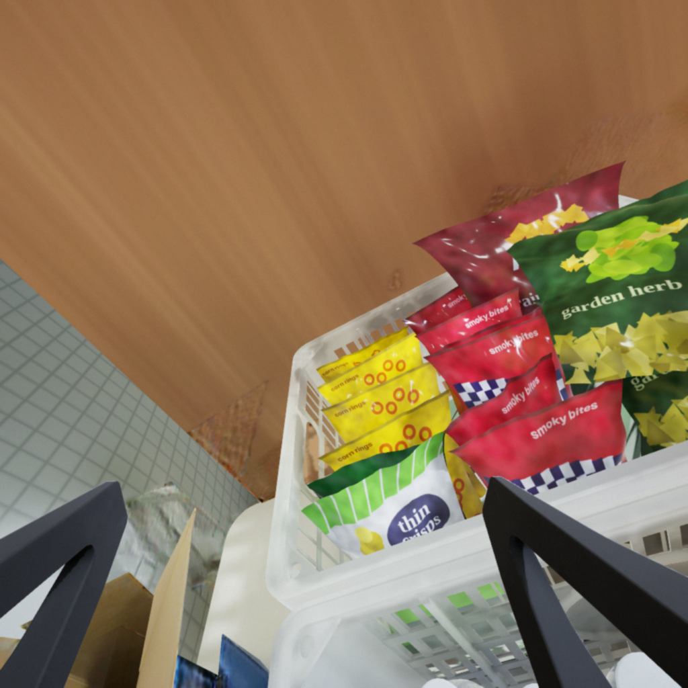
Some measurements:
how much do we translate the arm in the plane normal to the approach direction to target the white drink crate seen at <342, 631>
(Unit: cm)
right by 1.2, down by 16.8
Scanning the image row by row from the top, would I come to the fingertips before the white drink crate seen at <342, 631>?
yes
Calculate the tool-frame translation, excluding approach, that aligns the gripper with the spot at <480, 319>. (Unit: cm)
right by 16.8, down by 5.1
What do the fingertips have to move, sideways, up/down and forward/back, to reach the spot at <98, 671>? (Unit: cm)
left by 21.4, down by 34.3, forward by 14.1
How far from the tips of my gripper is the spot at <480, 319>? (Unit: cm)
33.4
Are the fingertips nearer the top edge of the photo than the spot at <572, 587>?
yes
